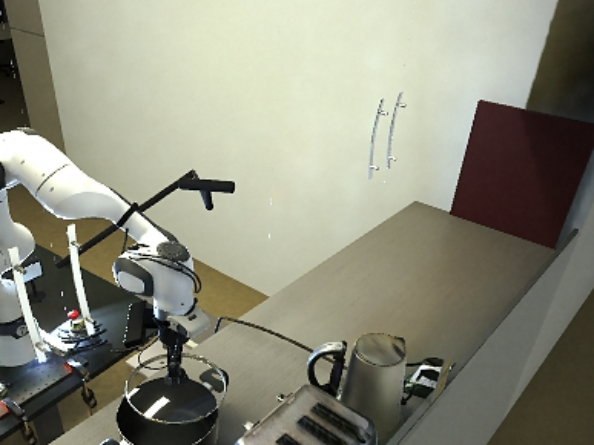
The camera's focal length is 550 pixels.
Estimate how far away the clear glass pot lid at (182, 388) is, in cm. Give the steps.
Actual size ≈ 24.7 cm
Opposite edges: (125, 388), (226, 388)
Apparent size = 226 - 125 = 101 px
Depth = focal length · actual size / apparent size = 550 · 24.7 / 101 = 134.5 cm
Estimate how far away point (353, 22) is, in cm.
238.8
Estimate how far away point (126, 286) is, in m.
1.19
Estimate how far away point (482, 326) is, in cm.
180.3
